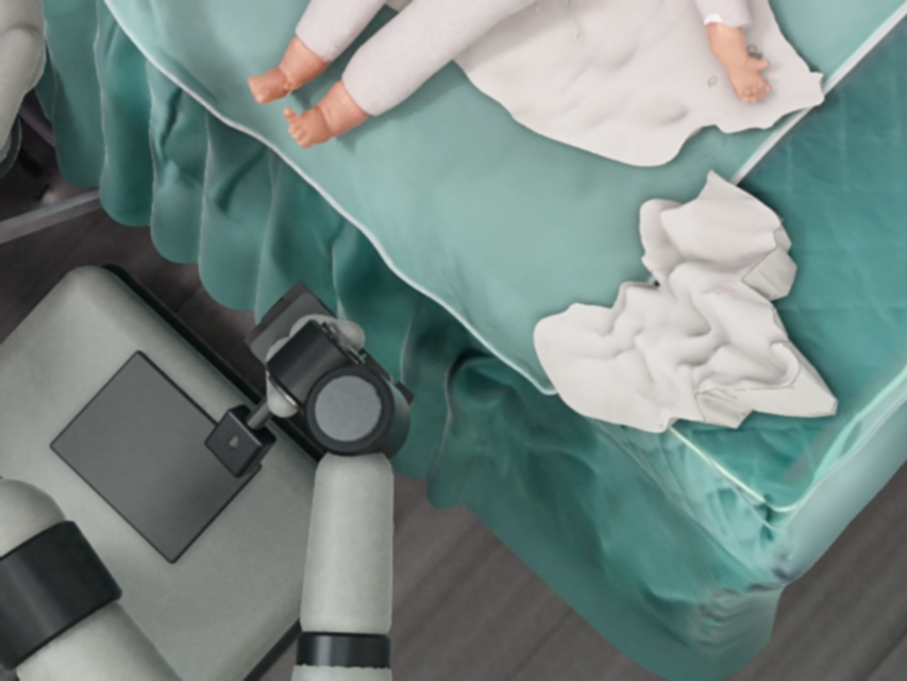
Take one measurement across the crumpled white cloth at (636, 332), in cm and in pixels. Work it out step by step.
Real span ≈ 21.4 cm
Endpoints: (540, 361), (790, 287)
Apparent span = √((790 - 540)² + (361 - 287)²) = 261 px
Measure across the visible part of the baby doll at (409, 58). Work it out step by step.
Real span ≈ 5.6 cm
Endpoints: (387, 24), (425, 81)
Apparent span = √((425 - 387)² + (81 - 24)²) = 69 px
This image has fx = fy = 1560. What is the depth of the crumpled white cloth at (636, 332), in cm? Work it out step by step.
Depth = focal length × real span / apparent span = 1560 × 21.4 / 261 = 127.9 cm
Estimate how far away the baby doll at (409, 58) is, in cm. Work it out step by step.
Depth = focal length × real span / apparent span = 1560 × 5.6 / 69 = 126.6 cm
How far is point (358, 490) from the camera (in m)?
1.055
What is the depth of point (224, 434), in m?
1.216
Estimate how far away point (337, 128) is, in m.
1.307
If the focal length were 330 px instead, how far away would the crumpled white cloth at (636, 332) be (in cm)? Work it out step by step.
Depth = focal length × real span / apparent span = 330 × 21.4 / 261 = 27.1 cm
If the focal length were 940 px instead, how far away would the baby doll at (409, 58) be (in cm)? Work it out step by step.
Depth = focal length × real span / apparent span = 940 × 5.6 / 69 = 76.3 cm
